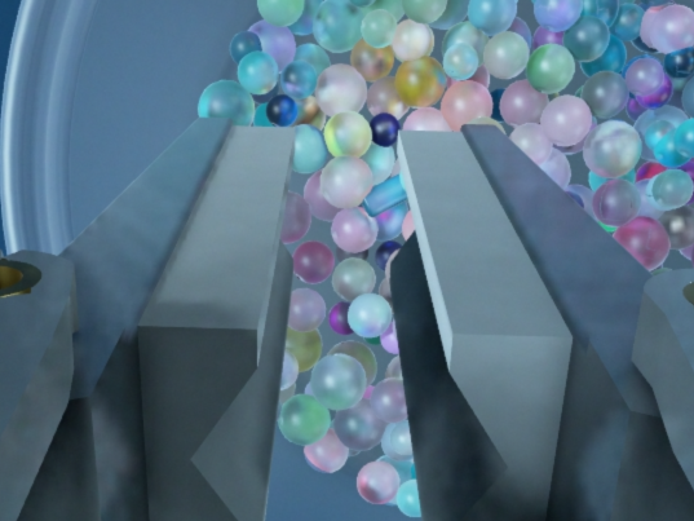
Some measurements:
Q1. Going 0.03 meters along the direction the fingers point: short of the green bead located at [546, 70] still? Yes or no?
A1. yes

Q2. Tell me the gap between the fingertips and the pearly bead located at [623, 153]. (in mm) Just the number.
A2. 69

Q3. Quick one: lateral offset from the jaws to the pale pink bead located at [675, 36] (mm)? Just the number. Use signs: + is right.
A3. 54

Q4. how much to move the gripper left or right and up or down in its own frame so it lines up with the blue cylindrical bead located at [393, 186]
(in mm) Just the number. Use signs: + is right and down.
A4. (9, 11)

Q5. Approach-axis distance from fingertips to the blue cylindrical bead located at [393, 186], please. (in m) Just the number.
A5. 0.054

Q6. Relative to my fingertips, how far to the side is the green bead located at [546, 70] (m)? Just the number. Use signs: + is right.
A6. 0.034

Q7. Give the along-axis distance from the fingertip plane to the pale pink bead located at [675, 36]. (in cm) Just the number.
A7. 5.4

